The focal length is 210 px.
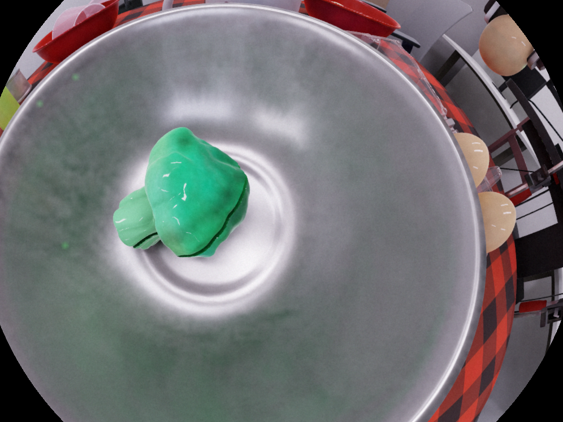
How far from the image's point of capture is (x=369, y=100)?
83mm

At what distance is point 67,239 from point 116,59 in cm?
9.2

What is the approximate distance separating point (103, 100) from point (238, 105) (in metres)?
0.080

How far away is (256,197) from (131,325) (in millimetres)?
92

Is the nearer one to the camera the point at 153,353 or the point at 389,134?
the point at 153,353

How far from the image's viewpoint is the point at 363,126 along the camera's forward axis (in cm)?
9.1

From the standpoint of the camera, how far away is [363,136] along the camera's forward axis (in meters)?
0.093

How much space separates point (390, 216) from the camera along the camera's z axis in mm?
82

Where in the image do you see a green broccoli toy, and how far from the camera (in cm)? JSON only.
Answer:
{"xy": [196, 209], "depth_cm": 6.1}

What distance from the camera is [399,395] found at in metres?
0.033

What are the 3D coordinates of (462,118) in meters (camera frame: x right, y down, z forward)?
(0.305, -0.155, 0.231)

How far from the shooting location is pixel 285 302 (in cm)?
9.3

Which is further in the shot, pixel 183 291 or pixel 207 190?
pixel 183 291

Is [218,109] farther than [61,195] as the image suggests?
Yes

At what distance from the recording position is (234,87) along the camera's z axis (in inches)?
4.16

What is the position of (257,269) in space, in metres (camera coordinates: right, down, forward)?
(-0.012, 0.029, 0.102)

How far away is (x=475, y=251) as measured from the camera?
0.145 feet

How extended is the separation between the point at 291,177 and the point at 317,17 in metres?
0.269
